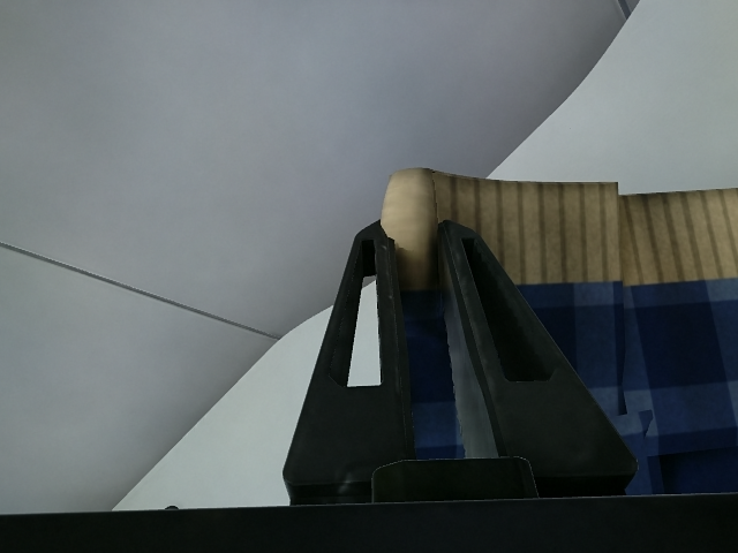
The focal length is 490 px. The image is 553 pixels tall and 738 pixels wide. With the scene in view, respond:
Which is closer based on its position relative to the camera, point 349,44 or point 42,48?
point 42,48

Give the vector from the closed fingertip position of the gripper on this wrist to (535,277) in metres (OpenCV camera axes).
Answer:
(0.040, 0.010, 0.027)

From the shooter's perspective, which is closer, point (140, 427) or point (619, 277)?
point (619, 277)

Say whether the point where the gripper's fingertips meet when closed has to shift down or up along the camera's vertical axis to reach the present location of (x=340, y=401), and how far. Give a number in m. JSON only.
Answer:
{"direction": "down", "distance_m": 0.029}

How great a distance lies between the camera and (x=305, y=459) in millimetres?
66

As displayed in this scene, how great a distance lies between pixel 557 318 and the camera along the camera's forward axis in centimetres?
15.2

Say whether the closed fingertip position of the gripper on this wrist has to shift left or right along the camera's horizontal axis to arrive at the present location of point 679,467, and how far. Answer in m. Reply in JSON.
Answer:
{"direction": "right", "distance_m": 0.090}

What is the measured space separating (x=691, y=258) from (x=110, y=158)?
323mm

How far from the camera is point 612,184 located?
15.7 centimetres

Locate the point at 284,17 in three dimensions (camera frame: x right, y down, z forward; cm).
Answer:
(-5.0, -15.2, 28.8)

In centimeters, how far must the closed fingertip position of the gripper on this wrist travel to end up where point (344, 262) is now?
32.5

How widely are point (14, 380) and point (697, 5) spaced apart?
1.831ft

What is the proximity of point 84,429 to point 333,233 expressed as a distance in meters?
0.318

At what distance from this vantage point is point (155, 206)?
0.351 m

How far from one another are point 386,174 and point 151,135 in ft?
0.563

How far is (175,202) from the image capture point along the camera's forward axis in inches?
13.91

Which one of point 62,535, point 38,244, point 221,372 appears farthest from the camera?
point 221,372

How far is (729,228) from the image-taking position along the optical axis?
0.548ft

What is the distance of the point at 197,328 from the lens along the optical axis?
450 mm

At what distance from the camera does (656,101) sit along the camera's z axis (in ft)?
0.879

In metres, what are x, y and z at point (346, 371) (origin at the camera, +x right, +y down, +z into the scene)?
(-0.005, 0.019, 0.099)

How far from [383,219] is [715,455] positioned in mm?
135

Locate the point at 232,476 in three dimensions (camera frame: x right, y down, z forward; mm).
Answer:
(-112, 164, 401)

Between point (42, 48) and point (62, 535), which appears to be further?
point (42, 48)

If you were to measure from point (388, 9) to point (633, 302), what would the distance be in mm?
236

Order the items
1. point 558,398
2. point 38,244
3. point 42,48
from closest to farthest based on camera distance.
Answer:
1. point 558,398
2. point 42,48
3. point 38,244

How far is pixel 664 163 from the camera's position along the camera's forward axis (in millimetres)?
253
